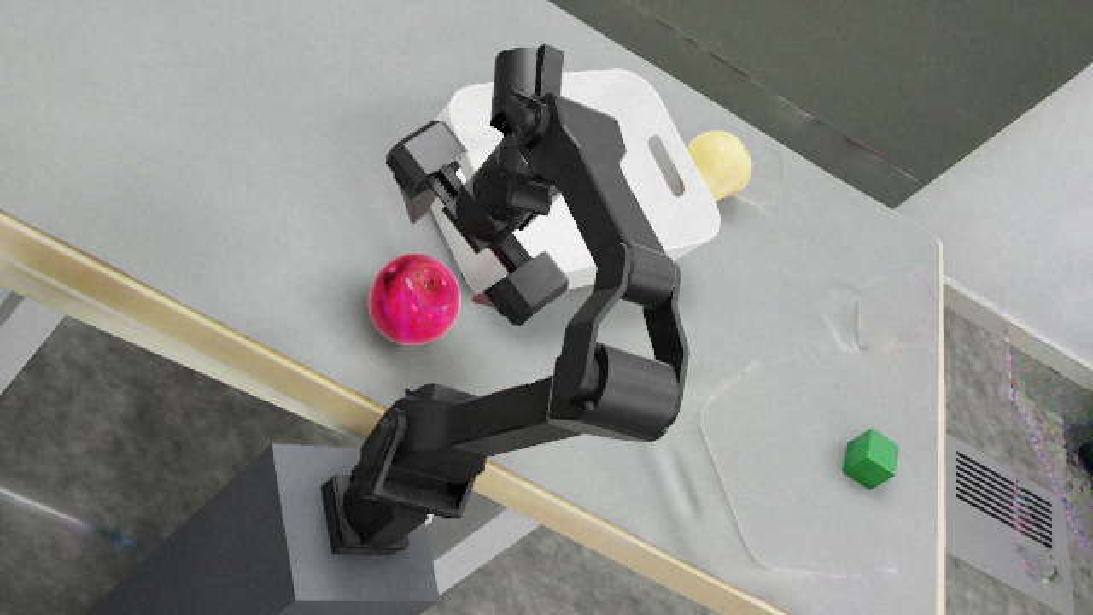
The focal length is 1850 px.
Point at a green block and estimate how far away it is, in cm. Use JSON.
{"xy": [866, 455], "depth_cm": 194.0}
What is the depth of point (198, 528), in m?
1.660
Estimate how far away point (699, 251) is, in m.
2.004
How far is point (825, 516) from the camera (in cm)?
191.7
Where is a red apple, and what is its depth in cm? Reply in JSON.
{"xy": [424, 296], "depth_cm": 164.5}
